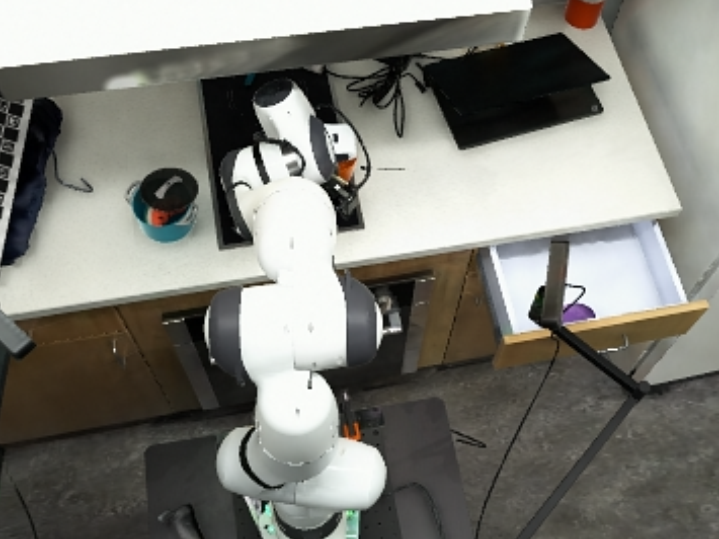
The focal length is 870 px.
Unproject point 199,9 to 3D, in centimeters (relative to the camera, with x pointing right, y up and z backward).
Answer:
(-21.8, 35.6, -120.7)

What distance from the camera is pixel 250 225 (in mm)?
1211

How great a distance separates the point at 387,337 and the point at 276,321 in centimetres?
114.2

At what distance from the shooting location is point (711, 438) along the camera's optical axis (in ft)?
8.26

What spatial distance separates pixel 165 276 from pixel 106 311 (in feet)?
0.51

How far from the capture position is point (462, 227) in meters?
1.82

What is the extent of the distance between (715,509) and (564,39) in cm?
140.5

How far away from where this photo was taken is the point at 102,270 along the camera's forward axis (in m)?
1.76

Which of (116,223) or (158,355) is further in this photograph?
(158,355)

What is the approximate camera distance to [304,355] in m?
1.05

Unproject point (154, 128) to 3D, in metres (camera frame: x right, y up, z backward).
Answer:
(-0.442, 0.305, -1.918)

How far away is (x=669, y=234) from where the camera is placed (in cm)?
207.2

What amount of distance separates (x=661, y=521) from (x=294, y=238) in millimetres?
1799

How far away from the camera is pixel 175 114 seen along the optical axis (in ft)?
6.35

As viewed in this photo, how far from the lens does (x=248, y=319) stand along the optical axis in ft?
3.43

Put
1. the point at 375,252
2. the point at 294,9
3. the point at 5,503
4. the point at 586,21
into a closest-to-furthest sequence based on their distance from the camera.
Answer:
the point at 294,9 < the point at 375,252 < the point at 586,21 < the point at 5,503

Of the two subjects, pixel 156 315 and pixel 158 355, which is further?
pixel 158 355
